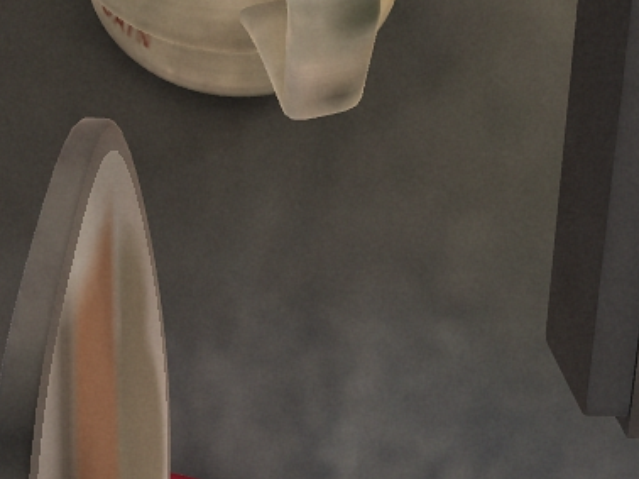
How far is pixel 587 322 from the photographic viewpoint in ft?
0.26

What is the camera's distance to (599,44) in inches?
3.03

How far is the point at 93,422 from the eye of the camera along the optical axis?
0.08 metres

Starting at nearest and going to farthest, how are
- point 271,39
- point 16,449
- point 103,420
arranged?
point 16,449 < point 103,420 < point 271,39

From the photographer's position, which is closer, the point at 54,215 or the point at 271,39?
the point at 54,215

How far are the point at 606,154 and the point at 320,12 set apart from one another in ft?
0.32

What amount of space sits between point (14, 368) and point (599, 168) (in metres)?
0.04

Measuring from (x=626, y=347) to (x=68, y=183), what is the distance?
0.04 meters

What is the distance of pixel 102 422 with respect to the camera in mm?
84

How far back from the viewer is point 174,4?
0.23 meters

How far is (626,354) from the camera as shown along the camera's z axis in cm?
7.7

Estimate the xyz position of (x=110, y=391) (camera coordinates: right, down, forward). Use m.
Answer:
(-0.016, 0.012, 0.087)

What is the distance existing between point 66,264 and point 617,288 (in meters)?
0.04

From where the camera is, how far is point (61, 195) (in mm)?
77

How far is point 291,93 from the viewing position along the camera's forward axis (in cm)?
19.3

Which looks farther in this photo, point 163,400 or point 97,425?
point 163,400

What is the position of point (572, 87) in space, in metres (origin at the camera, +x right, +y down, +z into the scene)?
(0.019, -0.011, 0.084)

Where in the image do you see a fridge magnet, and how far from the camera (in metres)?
(100, 298), 0.084 metres
